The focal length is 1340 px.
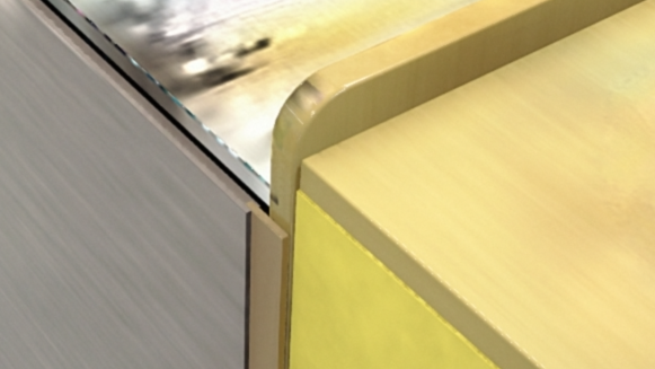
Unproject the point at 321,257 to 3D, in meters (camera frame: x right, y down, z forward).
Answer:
(-0.002, 0.021, 0.394)

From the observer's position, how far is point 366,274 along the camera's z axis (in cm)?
37.7

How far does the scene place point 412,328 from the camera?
0.369 metres

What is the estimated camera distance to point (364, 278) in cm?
37.9

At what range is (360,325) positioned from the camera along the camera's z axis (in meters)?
0.392

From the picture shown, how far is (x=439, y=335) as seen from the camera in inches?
14.13

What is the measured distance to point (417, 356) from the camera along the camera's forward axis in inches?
14.64

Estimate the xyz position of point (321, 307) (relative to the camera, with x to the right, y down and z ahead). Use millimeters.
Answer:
(-2, 37, 406)

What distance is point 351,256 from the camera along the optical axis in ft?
1.247

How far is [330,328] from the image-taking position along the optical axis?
0.407m

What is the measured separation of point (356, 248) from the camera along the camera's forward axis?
376mm

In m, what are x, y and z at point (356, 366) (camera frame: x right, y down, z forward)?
(0.009, 0.054, 0.403)
